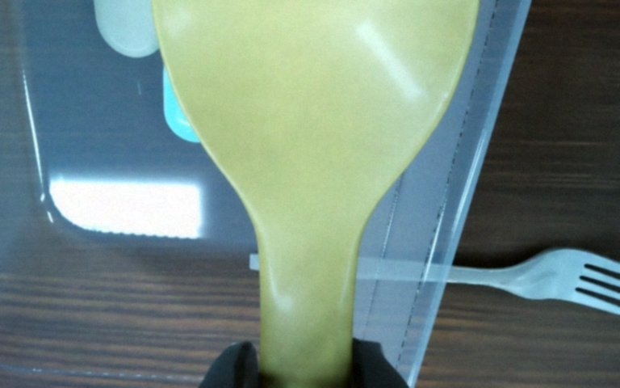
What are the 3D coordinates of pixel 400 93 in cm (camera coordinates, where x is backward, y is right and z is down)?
(-6.7, 1.0, -1.1)

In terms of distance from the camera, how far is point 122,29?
0.614ft

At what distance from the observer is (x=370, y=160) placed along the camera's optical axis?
6.8 centimetres

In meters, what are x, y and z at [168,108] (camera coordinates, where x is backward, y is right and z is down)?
(-0.201, -0.047, -0.028)

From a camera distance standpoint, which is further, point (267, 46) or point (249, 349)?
point (249, 349)

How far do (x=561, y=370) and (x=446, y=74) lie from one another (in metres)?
0.263

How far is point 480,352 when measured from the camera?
278mm

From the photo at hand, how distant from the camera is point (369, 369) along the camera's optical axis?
80 millimetres

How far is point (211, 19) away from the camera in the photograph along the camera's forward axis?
0.065 meters

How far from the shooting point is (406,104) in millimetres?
67

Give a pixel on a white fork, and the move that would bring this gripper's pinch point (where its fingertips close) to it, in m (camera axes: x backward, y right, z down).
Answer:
(543, 272), offset (-0.155, 0.097, 0.005)

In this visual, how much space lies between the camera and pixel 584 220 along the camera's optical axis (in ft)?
0.793

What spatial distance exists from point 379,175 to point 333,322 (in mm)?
20

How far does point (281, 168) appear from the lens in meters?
0.069

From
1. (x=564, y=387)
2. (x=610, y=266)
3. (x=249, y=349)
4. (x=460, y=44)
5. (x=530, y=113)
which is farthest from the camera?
(x=564, y=387)

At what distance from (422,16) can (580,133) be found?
0.181m

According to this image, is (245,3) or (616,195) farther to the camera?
(616,195)
